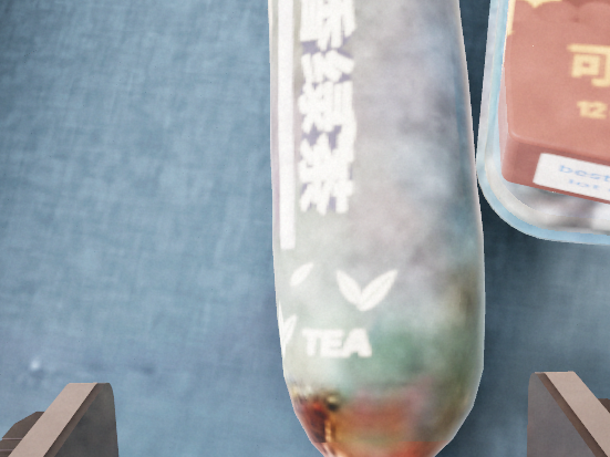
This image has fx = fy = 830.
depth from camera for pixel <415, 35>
9.0 inches.

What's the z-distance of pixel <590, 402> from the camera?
5.0 inches.

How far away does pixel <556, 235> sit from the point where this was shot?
8.2 inches.

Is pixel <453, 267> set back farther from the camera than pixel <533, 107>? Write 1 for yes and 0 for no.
1

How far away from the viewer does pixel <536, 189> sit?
8.1 inches.

